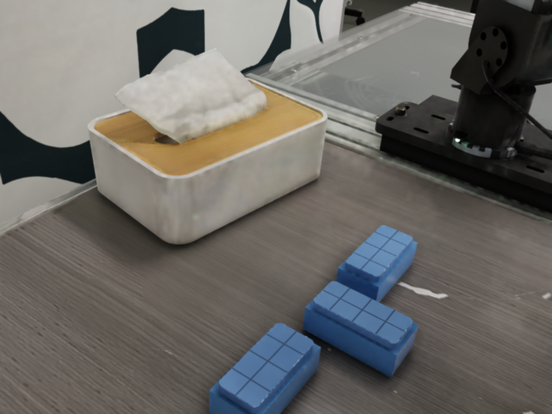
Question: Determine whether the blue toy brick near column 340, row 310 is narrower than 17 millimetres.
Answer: No

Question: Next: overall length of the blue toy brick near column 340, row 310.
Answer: 66 millimetres

